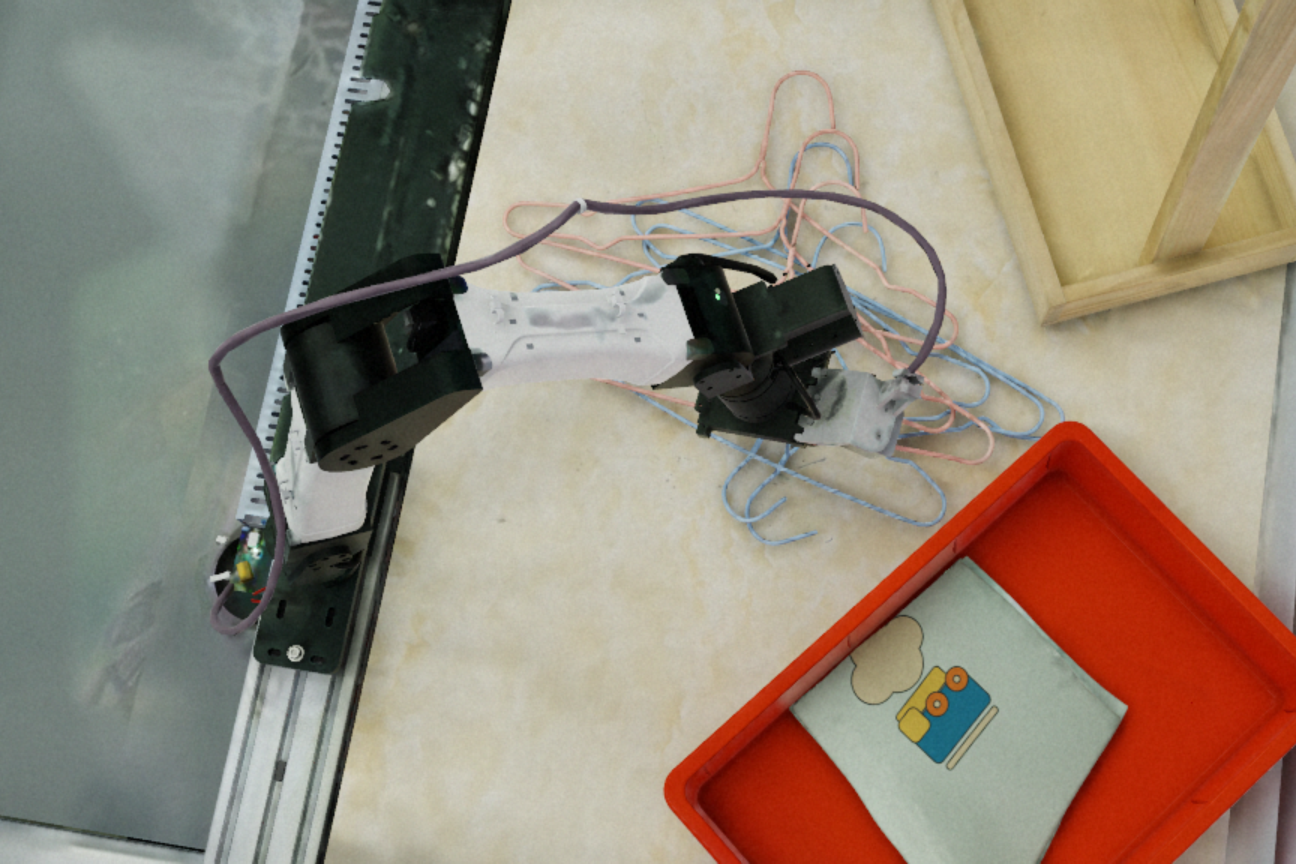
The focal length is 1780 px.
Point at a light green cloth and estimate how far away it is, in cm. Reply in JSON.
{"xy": [945, 708], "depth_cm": 140.6}
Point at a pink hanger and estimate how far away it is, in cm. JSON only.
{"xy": [675, 236], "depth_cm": 151.6}
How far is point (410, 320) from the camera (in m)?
1.064
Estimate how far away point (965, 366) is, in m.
1.488
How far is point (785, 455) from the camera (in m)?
1.475
